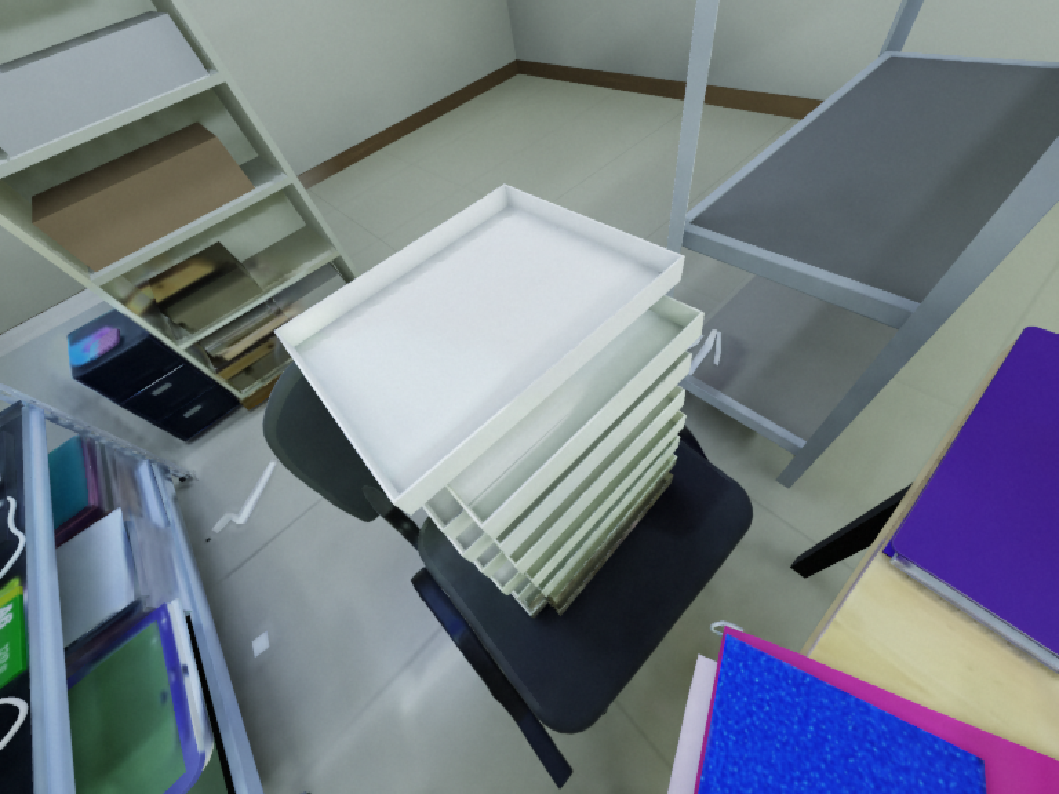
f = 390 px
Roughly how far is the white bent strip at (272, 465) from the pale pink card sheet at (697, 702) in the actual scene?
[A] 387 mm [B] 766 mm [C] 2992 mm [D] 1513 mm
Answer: D
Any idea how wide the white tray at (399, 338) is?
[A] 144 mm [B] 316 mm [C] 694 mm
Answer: B
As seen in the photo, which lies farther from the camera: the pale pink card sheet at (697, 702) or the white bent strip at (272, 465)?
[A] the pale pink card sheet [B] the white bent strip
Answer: B
